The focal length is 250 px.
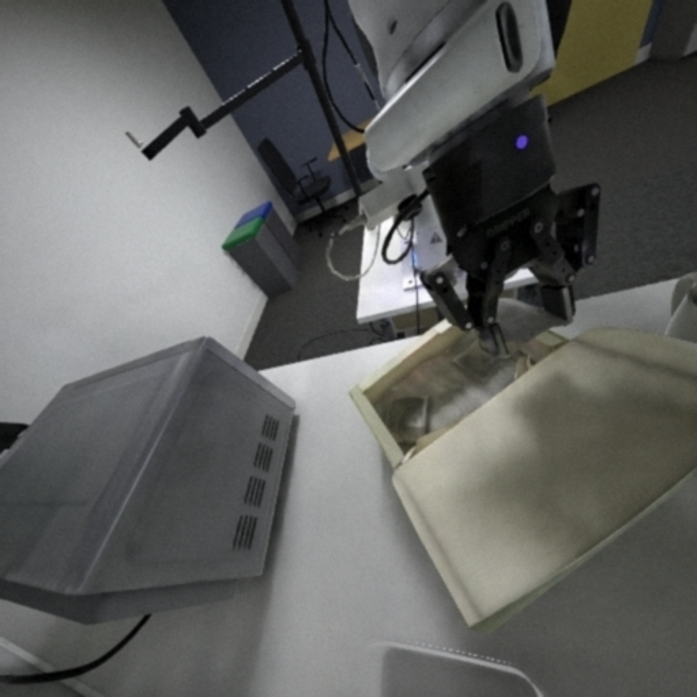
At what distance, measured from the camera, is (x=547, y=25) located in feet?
0.409

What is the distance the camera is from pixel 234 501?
1.129 feet

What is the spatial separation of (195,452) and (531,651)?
1.366 feet

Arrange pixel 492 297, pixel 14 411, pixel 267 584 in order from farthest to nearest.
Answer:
1. pixel 14 411
2. pixel 267 584
3. pixel 492 297

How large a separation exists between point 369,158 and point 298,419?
64.9 centimetres

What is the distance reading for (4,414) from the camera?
3.546 ft

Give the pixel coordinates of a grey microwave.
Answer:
(120,500)

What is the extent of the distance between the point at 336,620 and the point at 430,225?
0.826 m

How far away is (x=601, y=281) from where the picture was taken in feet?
4.436

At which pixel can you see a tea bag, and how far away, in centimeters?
(519,324), 23.2 centimeters

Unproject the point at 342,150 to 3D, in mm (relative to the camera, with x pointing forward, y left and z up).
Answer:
(952, 24, 768)

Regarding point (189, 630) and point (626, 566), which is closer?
point (626, 566)

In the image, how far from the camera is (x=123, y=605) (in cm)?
24.0

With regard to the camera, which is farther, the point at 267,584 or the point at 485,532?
the point at 267,584

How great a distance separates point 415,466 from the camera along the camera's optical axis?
26.9 centimetres

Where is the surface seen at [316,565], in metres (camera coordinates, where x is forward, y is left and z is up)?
(0.361, 0.047, -0.319)

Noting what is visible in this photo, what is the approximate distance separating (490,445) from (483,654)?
22.0 cm

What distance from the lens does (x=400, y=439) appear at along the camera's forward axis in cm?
35.9

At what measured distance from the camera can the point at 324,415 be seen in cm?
50.9

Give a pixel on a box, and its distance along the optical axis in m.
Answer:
(545, 458), 0.212 m
